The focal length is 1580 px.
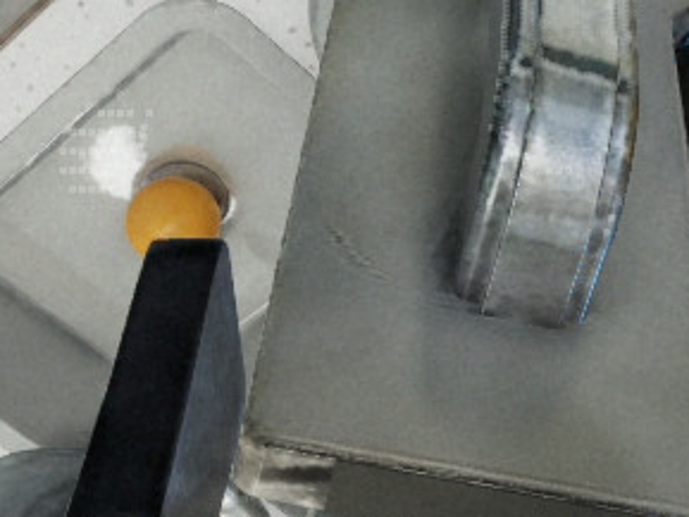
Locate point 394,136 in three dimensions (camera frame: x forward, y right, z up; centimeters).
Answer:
(23.0, 0.7, 1.8)

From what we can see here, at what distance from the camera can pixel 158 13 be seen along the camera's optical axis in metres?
0.61

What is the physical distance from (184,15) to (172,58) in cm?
9.2

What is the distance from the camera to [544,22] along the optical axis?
19.9 cm

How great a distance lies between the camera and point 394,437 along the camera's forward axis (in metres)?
0.18

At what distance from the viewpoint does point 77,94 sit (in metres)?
0.64

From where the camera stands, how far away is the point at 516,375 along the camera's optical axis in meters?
0.20

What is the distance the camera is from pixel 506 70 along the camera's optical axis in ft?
0.65

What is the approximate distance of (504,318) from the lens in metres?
0.20

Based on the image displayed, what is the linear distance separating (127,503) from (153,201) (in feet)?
1.97

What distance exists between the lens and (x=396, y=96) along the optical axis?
0.24 meters

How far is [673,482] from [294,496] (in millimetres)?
44

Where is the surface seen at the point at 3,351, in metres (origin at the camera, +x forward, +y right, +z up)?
(0.773, -0.159, -0.043)

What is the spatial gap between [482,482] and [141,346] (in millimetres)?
54

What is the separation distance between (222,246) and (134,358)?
0.02m

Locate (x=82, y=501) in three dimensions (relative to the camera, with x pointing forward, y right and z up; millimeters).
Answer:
(128, -20, -19)

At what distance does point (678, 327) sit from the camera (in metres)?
0.21
